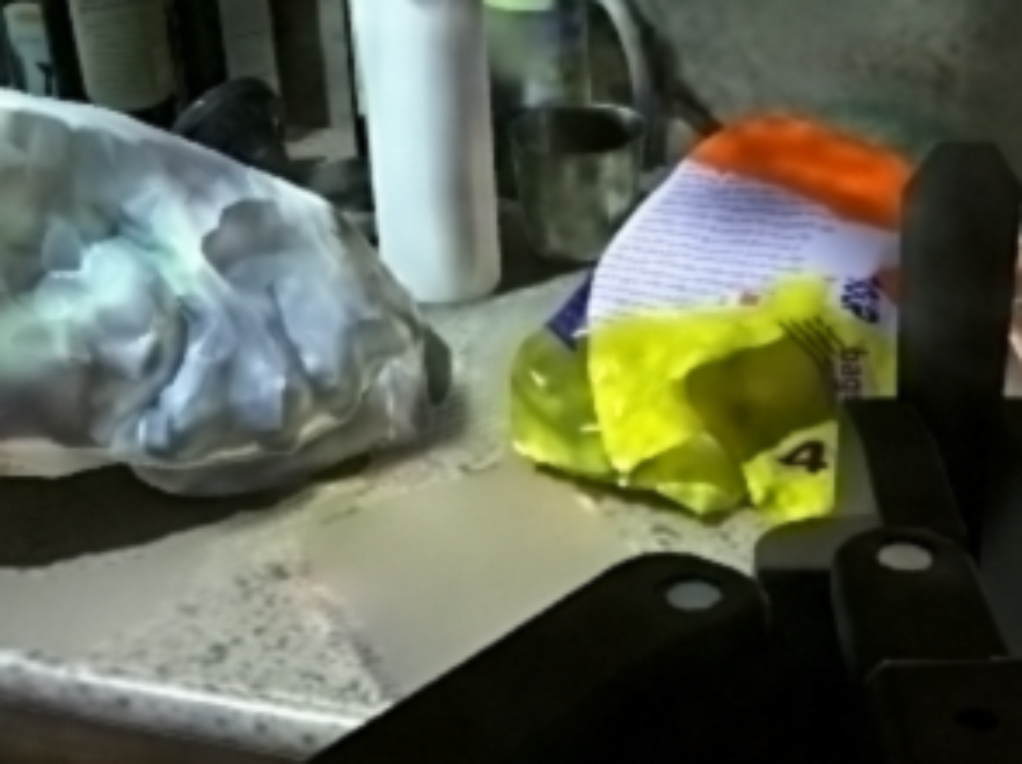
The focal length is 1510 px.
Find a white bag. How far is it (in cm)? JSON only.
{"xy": [192, 314], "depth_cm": 70.0}
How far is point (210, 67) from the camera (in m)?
1.088
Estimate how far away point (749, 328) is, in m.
0.725
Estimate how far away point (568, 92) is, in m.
1.034
